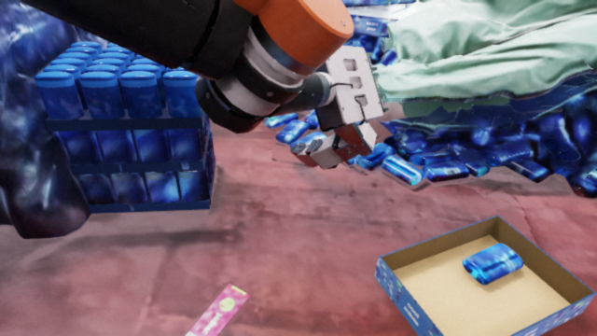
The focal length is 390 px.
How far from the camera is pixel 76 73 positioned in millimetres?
418

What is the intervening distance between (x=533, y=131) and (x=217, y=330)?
1.819ft

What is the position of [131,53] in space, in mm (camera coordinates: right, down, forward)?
(-203, -138, 470)

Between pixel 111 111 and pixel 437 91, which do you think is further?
pixel 437 91

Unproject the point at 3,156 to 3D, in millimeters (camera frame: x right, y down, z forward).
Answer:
(-306, -12, 401)

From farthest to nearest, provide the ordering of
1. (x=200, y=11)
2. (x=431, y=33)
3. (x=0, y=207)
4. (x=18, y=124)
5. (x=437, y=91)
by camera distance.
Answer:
1. (x=431, y=33)
2. (x=437, y=91)
3. (x=0, y=207)
4. (x=18, y=124)
5. (x=200, y=11)

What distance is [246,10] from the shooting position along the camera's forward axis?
275 mm

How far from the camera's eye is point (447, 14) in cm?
61.6

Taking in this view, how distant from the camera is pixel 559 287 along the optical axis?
424mm

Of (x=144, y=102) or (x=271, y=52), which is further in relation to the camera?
(x=144, y=102)

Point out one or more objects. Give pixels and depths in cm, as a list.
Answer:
- pink paper slip (222, 305): 39.8 cm
- loose blue pack (489, 263): 43.4 cm

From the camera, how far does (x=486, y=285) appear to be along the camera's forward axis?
1.391 feet

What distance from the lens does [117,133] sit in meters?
0.443

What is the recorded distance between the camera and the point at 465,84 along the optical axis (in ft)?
1.755

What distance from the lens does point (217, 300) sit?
0.403 m

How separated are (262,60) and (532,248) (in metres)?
0.375

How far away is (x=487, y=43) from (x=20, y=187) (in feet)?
2.125

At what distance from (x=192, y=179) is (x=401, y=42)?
40.9cm
